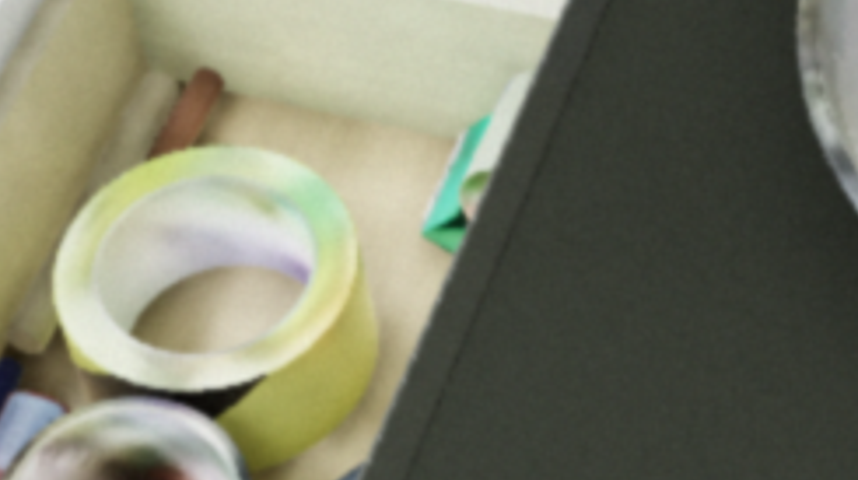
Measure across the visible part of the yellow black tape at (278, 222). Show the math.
Physical size ≈ 11.8 cm
Opposite edges: (167, 154), (271, 465)
Size in pixels = √((271 − 167)² + (465 − 154)²) = 328 px
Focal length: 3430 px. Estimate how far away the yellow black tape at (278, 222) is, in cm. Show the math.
Depth = focal length × physical size ÷ size in pixels = 3430 × 11.8 ÷ 328 = 123.4 cm
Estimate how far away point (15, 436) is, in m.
1.198
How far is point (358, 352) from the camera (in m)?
1.193
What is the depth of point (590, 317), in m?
0.514
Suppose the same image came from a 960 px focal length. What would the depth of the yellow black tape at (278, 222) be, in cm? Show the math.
Depth = focal length × physical size ÷ size in pixels = 960 × 11.8 ÷ 328 = 34.5 cm
